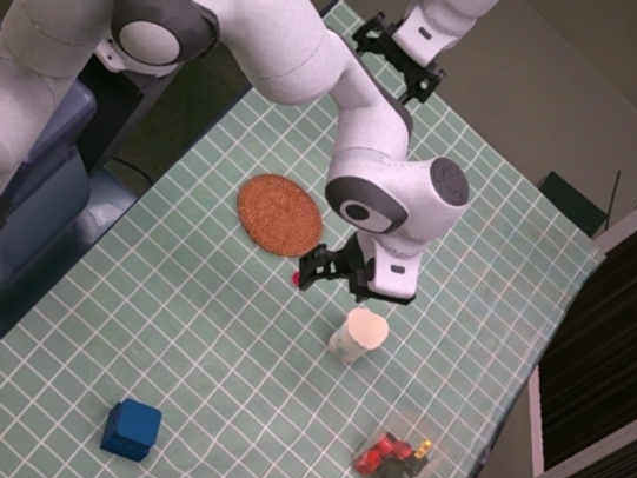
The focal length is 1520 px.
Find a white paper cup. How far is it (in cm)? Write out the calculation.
Location: (365, 327)
Edge pixels: (341, 361), (375, 314)
Span in the image = sqrt((375 - 341)**2 + (361 - 314)**2) = 58 px
Real span ~ 9.5 cm
Distance = focal length * real span / span in the image = 1520 * 9.5 / 58 = 249.0 cm
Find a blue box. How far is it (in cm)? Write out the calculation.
Location: (120, 432)
Edge pixels: (121, 456), (141, 402)
Span in the image = sqrt((141 - 121)**2 + (456 - 402)**2) = 58 px
Real span ~ 8.4 cm
Distance = focal length * real span / span in the image = 1520 * 8.4 / 58 = 220.1 cm
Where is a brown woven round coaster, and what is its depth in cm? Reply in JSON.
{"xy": [279, 201], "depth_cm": 251.9}
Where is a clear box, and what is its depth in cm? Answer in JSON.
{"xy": [393, 467], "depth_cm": 231.1}
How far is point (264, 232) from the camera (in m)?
2.476
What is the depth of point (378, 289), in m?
2.016
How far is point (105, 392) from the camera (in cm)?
220.7
